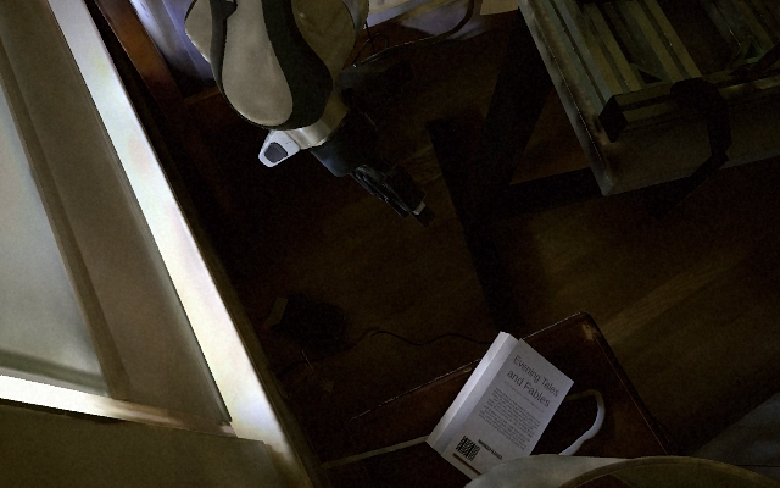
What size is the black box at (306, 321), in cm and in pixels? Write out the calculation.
Physical size ≈ 18.1 cm
Edge pixels: (273, 309), (339, 333)
Size in pixels = √((339 − 273)² + (333 − 309)²) = 70 px
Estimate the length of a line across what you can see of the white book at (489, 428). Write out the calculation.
Physical size ≈ 19.4 cm
Edge pixels: (461, 470), (540, 355)
Size in pixels = √((540 − 461)² + (470 − 355)²) = 140 px
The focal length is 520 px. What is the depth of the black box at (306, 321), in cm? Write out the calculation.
Depth = focal length × physical size / size in pixels = 520 × 18.1 / 70 = 134.5 cm
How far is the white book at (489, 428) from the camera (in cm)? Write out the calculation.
Depth = focal length × physical size / size in pixels = 520 × 19.4 / 140 = 72.1 cm
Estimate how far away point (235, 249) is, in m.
1.409
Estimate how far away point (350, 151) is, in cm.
58.4
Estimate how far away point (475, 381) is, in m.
0.751
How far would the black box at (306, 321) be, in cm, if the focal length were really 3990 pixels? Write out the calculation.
Depth = focal length × physical size / size in pixels = 3990 × 18.1 / 70 = 1031.7 cm
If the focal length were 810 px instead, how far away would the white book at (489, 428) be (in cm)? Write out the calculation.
Depth = focal length × physical size / size in pixels = 810 × 19.4 / 140 = 112.2 cm
